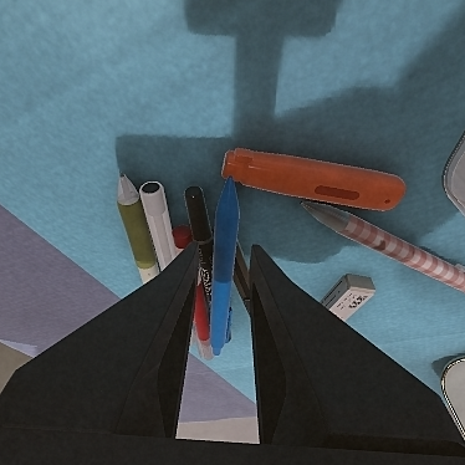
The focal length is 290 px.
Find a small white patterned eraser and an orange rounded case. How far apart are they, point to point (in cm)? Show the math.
Small white patterned eraser: pixel (353, 289), depth ≈ 16.0 cm
Orange rounded case: pixel (363, 182), depth ≈ 10.9 cm
Offset in the image plane ≈ 5.8 cm
Depth offset = 16.0 − 10.9 = 5.1 cm
Straight-line distance = √(offset in the image plane² + depth offset²) = √(5.8² + 5.1²) = 7.7 cm
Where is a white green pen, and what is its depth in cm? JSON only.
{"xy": [142, 248], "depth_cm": 14.2}
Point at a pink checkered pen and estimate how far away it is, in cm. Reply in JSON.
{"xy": [456, 280], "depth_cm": 14.9}
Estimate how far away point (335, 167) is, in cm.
11.0
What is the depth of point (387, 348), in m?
0.233
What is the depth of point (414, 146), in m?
0.110
